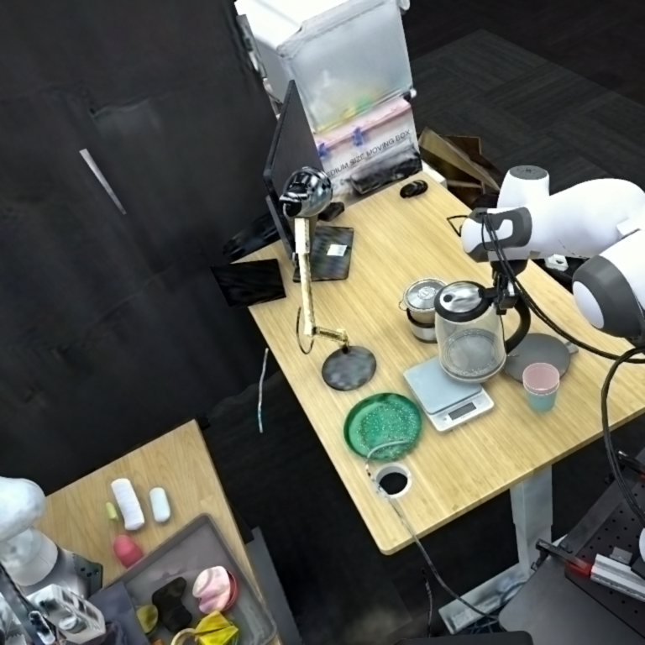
Prompt: Judge whether the small white rounded block at x=162, y=506 lies more than 2.2 m away from the camera.
Options: Yes | No
Response: No

Prompt: Judge whether the black flat panel at x=269, y=285 lies more than 3.1 m away from the camera.
Options: Yes | No
Response: No

Prompt: Judge whether the black grey elongated block at x=395, y=169 lies more than 1.6 m away from the camera.
Options: No | Yes
Response: Yes

